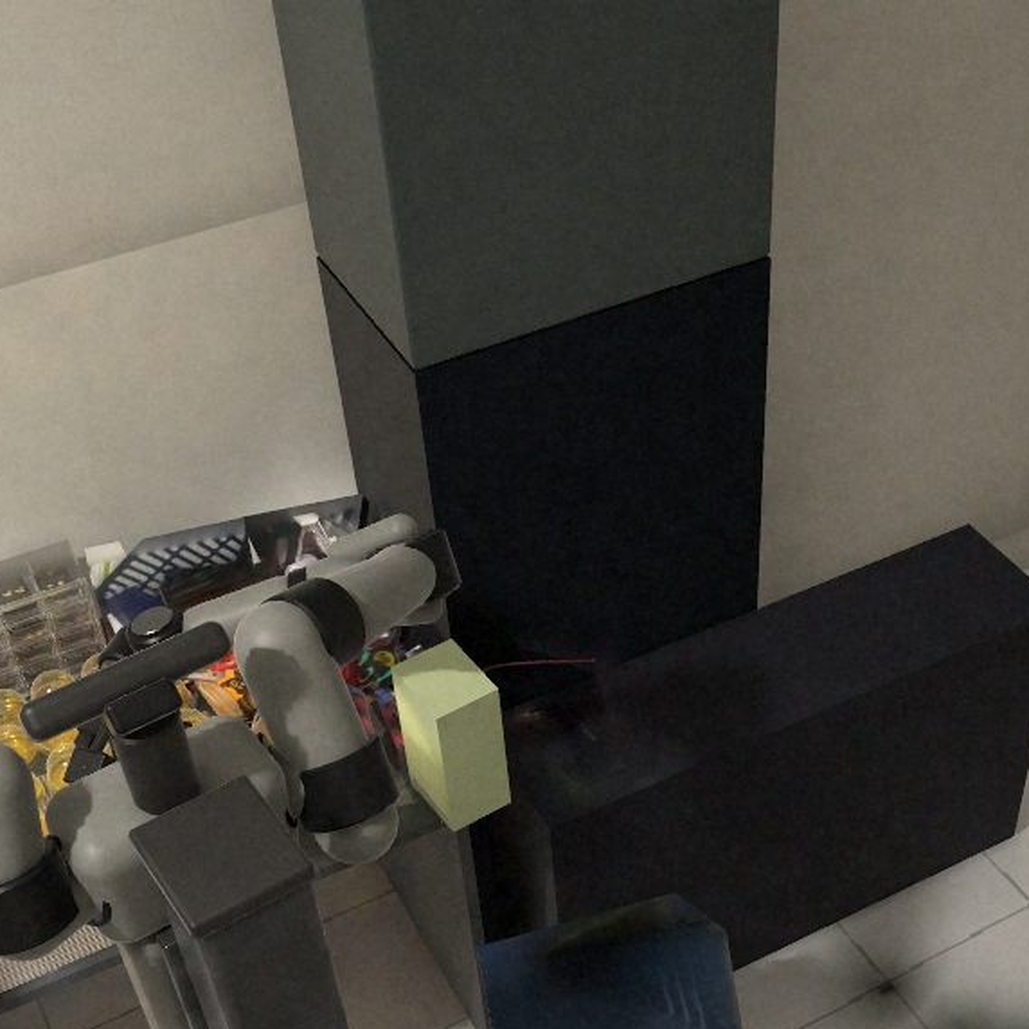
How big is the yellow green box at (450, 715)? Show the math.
True size ~ 23.0 cm
Edge pixels: (438, 644), (469, 823)
Size in pixels = sqrt((469 - 438)**2 + (823 - 644)**2) = 182 px
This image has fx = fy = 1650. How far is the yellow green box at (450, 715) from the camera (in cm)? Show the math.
Distance = focal length * true size / size in pixels = 1650 * 23.0 / 182 = 208.5 cm
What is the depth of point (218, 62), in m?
1.996
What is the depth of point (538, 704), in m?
2.408
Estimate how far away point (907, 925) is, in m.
2.770
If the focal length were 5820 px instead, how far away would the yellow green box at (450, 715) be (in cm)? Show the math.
Distance = focal length * true size / size in pixels = 5820 * 23.0 / 182 = 735.5 cm
